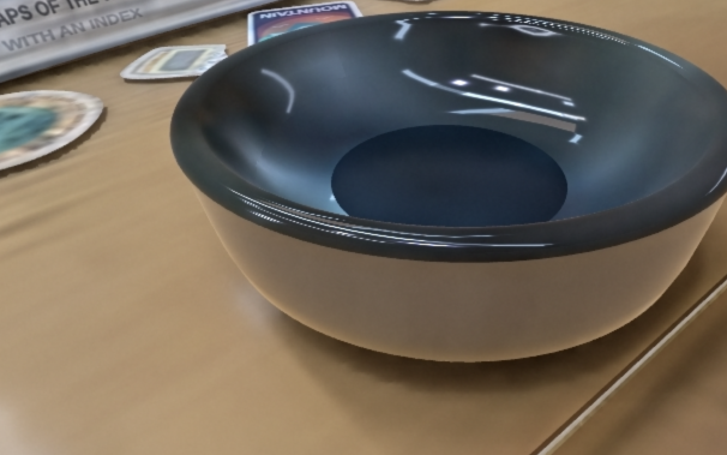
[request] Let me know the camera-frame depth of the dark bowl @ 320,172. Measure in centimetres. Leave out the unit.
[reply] 11.3
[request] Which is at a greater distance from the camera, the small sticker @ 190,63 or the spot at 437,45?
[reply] small sticker @ 190,63
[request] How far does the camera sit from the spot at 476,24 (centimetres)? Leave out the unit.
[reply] 13.2
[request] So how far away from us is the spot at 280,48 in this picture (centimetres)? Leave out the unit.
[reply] 12.3
